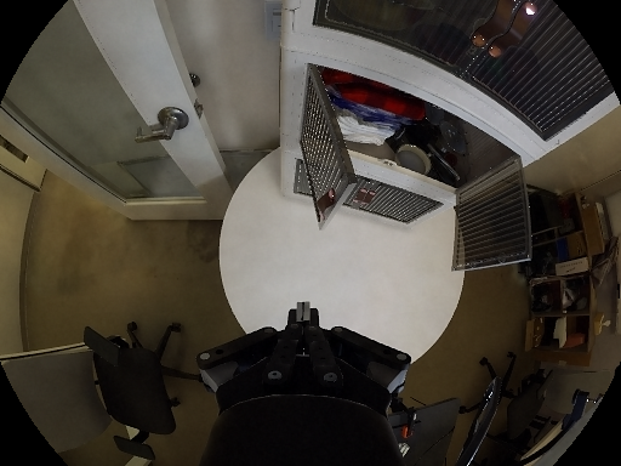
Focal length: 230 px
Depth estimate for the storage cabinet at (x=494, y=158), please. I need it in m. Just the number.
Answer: 0.385
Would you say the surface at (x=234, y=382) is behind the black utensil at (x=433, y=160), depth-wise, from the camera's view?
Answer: no
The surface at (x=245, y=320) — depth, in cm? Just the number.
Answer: 65.0
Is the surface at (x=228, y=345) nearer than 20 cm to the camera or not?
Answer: yes
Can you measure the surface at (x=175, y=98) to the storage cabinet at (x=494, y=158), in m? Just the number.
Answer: 0.761
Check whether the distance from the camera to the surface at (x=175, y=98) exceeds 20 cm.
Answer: yes
